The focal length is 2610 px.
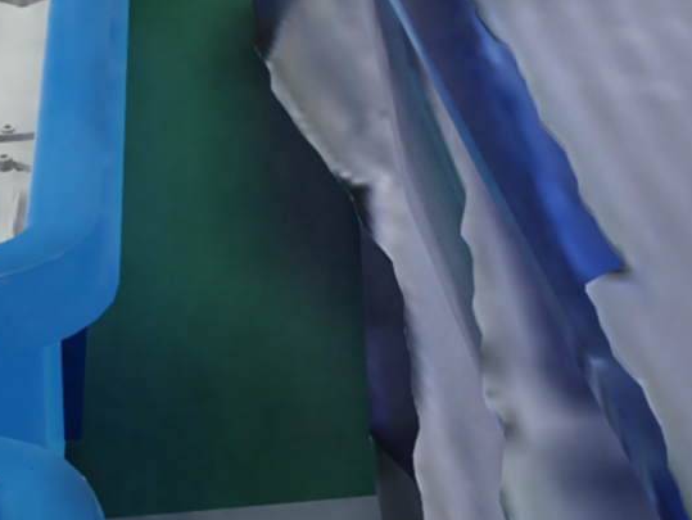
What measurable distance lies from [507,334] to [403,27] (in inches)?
5.47

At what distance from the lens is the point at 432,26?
468mm

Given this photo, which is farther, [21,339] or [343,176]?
[343,176]

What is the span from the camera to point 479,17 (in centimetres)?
45.9

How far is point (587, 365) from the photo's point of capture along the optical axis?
35.3 centimetres

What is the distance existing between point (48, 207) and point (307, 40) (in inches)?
6.81

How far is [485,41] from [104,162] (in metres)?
0.070

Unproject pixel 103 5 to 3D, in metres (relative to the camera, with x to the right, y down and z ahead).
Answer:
(-0.048, -0.050, 0.518)

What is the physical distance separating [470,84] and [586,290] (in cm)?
8.9

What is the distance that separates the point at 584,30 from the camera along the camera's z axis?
452mm

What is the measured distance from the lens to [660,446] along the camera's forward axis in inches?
12.98

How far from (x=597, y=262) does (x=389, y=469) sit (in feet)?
0.284

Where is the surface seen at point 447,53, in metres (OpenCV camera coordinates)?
(0.018, -0.036, 0.455)

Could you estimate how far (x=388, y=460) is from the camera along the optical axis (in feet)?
1.479

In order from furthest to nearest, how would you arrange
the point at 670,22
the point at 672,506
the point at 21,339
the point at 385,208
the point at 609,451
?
the point at 385,208, the point at 670,22, the point at 21,339, the point at 609,451, the point at 672,506

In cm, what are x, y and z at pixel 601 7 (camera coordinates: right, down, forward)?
(4.5, -4.5, 46.2)

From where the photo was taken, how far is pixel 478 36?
18.21 inches

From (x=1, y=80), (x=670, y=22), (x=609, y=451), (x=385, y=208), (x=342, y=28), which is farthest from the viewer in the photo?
(x=1, y=80)

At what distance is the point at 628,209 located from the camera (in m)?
0.384

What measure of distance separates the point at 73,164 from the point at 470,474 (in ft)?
0.290

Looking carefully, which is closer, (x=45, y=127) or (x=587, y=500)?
(x=587, y=500)

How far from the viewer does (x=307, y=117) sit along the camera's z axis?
55.9 centimetres

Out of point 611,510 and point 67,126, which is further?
point 67,126
